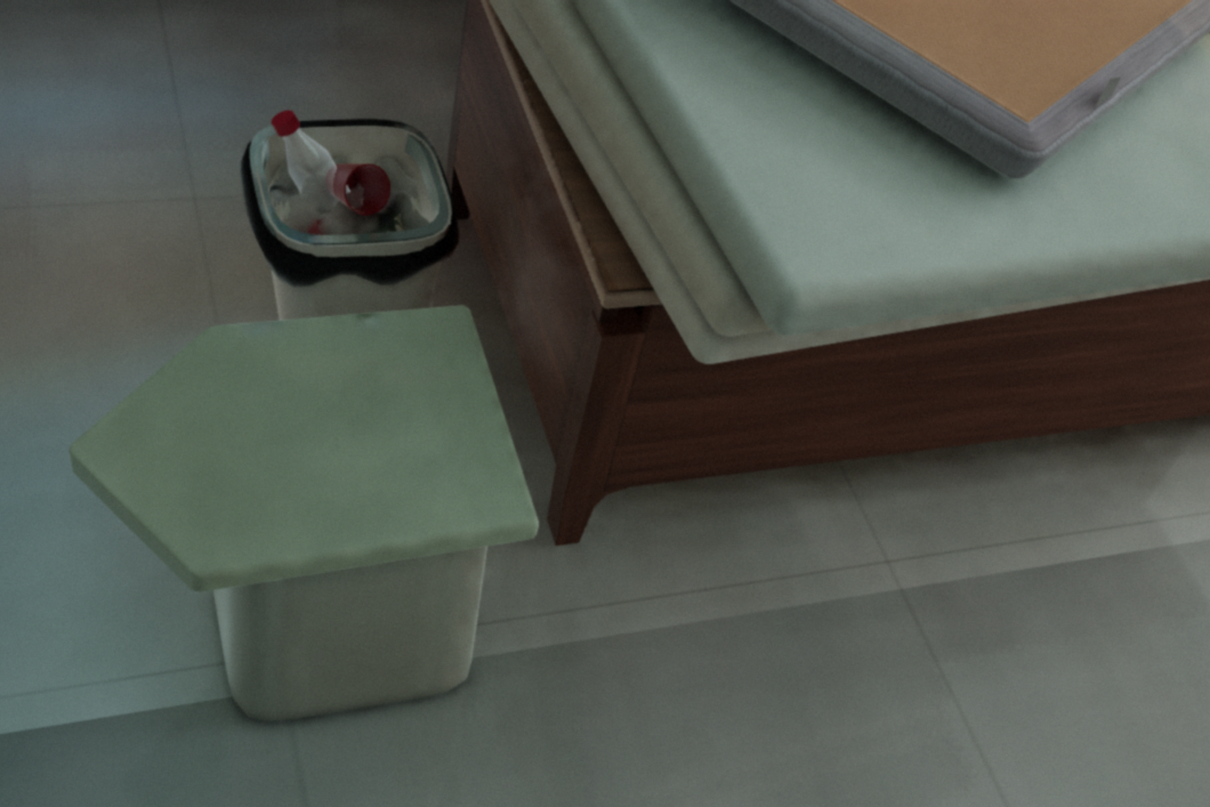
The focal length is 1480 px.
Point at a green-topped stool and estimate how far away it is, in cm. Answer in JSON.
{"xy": [271, 509], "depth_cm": 141.0}
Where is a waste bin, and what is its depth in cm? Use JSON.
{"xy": [382, 218], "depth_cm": 184.7}
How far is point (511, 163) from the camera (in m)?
1.872
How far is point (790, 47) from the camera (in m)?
1.572
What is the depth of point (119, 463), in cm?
141.0
